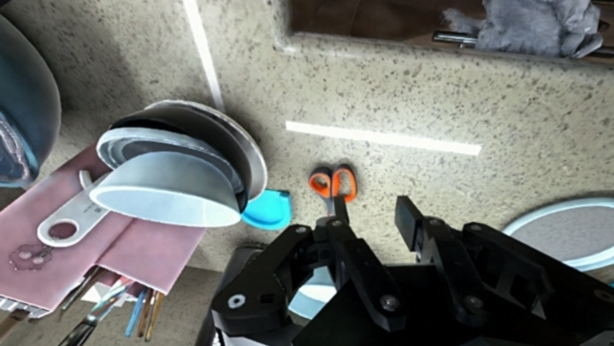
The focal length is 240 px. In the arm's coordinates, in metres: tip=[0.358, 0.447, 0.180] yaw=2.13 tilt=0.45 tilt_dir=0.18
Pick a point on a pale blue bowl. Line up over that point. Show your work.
Pale blue bowl: at (162, 185)
Where the gripper would land: (374, 104)
Error right in the picture ≈ -0.190 m
Error up in the picture ≈ -0.031 m
Picture right, in the arm's axes = (cos(yaw), sin(yaw)) = (cos(2.13), sin(2.13)) = (-0.531, 0.848)
Picture up, in the arm's axes = (-sin(yaw), cos(yaw)) = (-0.848, -0.531)
Move = error right × picture right + error up × picture up = -0.190 × (-0.531, 0.848) + (-0.031) × (-0.848, -0.531) = (0.127, -0.145) m
Target = tip + move = (0.358, 0.447) + (0.127, -0.145) = (0.485, 0.302) m
Distance to move = √(0.127² + (-0.145)²) = 0.193 m
Lined up to begin with (within 0.02 m)? 0.193 ≥ 0.02, so no
